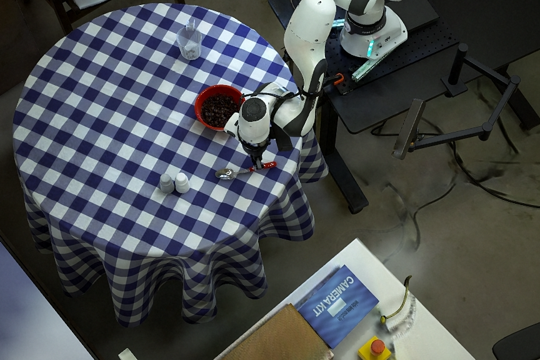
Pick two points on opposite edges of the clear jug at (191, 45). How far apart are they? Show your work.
Real size ~ 10.9 cm
Endpoints: (185, 26), (196, 58)
Size in the image = sqrt((196 - 185)**2 + (58 - 26)**2) = 34 px
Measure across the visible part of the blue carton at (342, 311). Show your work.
Real size ~ 14.8 cm
Endpoints: (320, 288), (356, 325)
Size in the image = sqrt((356 - 320)**2 + (325 - 288)**2) = 52 px
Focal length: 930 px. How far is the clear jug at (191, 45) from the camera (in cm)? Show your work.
Distance from the camera = focal length * real size / size in the image = 930 * 10.9 / 34 = 298.1 cm
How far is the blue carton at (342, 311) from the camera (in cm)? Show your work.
Distance from the camera = focal length * real size / size in the image = 930 * 14.8 / 52 = 264.7 cm
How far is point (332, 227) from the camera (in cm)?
362.3
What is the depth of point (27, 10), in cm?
400.0
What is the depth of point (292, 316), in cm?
260.8
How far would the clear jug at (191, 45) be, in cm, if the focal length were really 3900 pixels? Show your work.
Distance from the camera = focal length * real size / size in the image = 3900 * 10.9 / 34 = 1250.3 cm
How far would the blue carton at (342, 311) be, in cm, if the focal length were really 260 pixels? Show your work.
Distance from the camera = focal length * real size / size in the image = 260 * 14.8 / 52 = 74.0 cm
